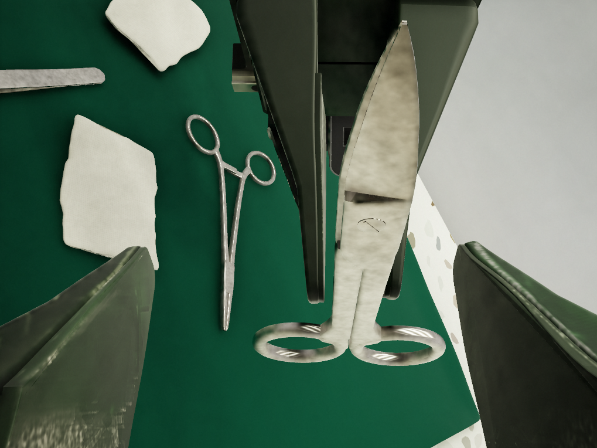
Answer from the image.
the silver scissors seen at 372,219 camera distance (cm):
12
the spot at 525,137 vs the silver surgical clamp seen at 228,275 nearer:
silver surgical clamp seen at 228,275
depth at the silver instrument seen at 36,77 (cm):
34
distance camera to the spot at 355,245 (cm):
13
